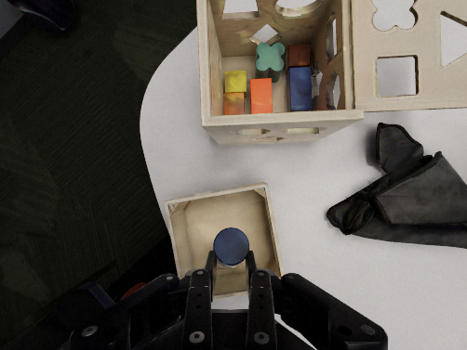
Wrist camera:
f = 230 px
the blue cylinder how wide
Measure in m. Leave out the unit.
0.028

